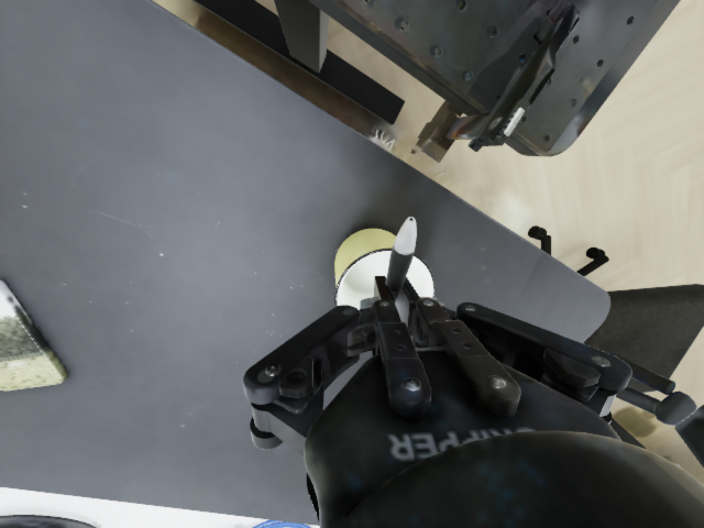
(1) Estimate the camera's range to point x=265, y=451. Give it in centimeters.
Solution: 44.0
(2) Which one's nearer, point x=681, y=206 or point x=149, y=106?
Solution: point x=149, y=106
(3) What's the distance from my viewpoint to point x=418, y=276 (centimeters)?
Solution: 26.6
(4) What's the range from the camera to point x=482, y=273 (centimeters)?
Solution: 34.5
(5) Does the camera see point x=39, y=393 at a greater distance than point x=453, y=422? (yes/no)
Solution: yes
(6) Judging from the image, how far is point x=681, y=206 from point x=149, y=106 (centimeters)?
Solution: 196.5
